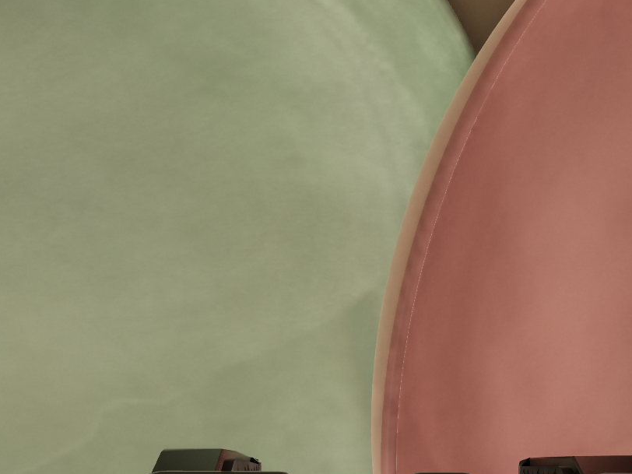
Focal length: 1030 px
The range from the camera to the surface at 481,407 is 18.2 cm.
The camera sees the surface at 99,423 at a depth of 20.1 cm.
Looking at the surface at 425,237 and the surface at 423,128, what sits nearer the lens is the surface at 425,237.
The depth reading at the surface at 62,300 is 19.6 cm.
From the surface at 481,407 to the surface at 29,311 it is 8.6 cm.
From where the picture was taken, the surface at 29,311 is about 19.5 cm away.
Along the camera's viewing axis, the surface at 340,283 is 20.6 cm out.
